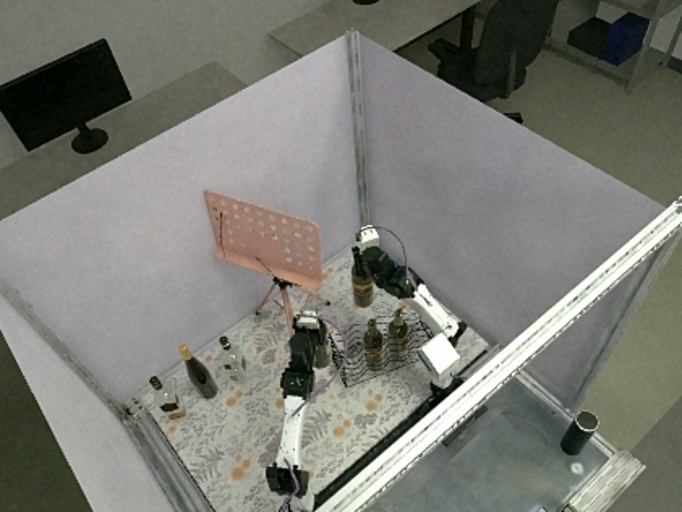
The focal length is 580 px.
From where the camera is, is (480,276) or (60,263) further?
(480,276)

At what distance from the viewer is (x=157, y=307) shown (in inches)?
76.53

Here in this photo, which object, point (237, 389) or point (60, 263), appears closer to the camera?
point (60, 263)

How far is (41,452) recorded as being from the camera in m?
2.815

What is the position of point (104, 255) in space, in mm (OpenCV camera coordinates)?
(-689, -2, 1673)

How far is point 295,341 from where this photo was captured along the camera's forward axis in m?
1.505

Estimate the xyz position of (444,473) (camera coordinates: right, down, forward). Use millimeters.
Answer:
(337, 708, 1851)

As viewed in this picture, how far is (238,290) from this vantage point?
7.161 feet

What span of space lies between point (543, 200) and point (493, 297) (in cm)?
54.8

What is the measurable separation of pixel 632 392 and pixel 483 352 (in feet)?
3.663

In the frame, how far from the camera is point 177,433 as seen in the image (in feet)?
6.617

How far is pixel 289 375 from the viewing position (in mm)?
1513

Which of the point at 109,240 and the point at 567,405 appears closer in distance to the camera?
the point at 109,240

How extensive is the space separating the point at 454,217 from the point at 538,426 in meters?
0.758

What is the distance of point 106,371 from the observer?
6.431 feet

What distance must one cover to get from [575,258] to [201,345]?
1395mm

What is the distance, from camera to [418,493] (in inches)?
71.62
